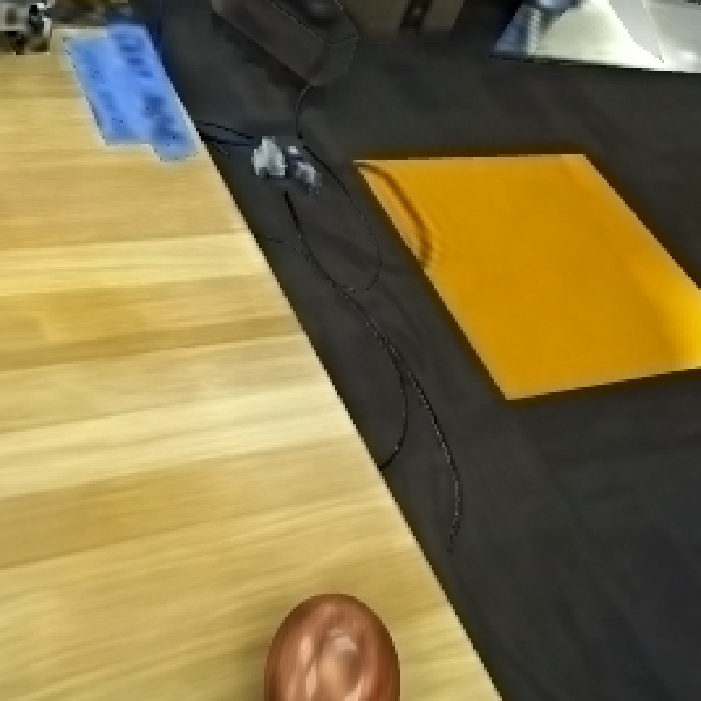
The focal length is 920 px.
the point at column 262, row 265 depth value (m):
0.428
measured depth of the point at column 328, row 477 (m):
0.359
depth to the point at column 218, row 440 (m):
0.352
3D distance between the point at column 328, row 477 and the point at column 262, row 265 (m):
0.117
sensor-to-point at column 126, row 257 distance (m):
0.401
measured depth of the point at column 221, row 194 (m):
0.452
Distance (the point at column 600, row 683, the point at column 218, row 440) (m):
1.010
